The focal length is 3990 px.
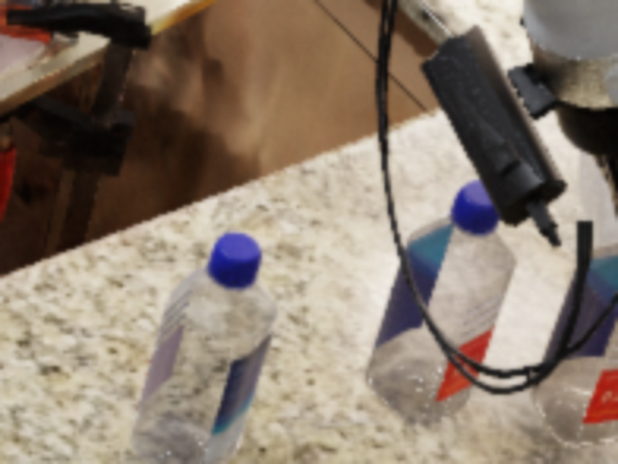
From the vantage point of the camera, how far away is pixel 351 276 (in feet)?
8.86

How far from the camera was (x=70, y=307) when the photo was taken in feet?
8.60

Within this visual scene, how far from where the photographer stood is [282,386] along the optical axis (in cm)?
261.0

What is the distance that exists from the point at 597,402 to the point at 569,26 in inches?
13.82

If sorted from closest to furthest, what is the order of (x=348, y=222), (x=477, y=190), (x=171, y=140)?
(x=477, y=190), (x=348, y=222), (x=171, y=140)

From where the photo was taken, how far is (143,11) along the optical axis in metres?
2.81

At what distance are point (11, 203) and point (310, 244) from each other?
846 mm

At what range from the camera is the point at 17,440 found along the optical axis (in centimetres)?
252.4

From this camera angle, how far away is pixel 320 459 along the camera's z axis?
8.430 feet

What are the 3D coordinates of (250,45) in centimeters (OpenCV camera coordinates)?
(-4.6, -14.7, 316.0)

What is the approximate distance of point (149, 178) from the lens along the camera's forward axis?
3.33 meters

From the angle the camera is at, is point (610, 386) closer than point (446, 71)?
No

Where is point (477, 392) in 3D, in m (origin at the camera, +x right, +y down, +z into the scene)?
(0.112, 0.106, 2.645)

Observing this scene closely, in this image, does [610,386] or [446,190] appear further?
[446,190]

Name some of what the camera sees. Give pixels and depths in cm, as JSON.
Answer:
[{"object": "empty water bottle", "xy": [225, 342], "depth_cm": 243.9}]

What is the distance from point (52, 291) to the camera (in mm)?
2628

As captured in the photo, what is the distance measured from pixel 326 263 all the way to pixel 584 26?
432 millimetres

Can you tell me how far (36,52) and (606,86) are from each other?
22.73 inches
